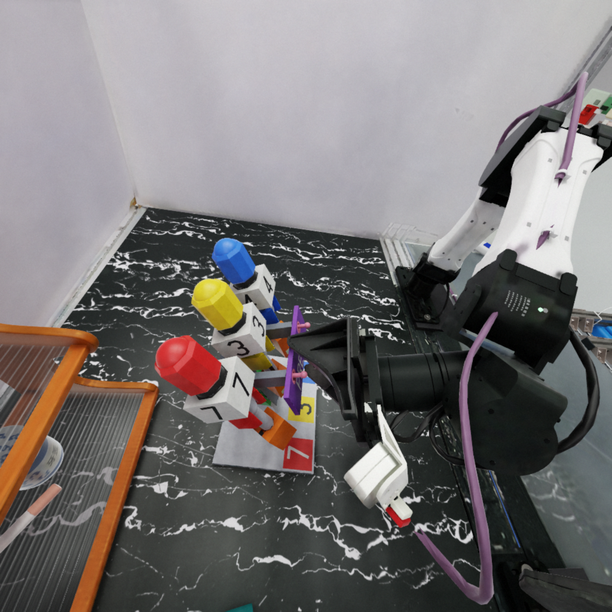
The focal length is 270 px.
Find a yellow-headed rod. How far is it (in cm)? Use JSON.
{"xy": [225, 314], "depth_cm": 26.3}
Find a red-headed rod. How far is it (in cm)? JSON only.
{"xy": [186, 360], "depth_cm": 20.7}
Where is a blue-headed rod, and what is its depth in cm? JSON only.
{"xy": [230, 251], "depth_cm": 29.7}
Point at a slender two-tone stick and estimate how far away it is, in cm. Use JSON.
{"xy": [12, 529], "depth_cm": 29.5}
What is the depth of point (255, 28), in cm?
51.3
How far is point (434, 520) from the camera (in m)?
0.397
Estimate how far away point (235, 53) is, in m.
0.543
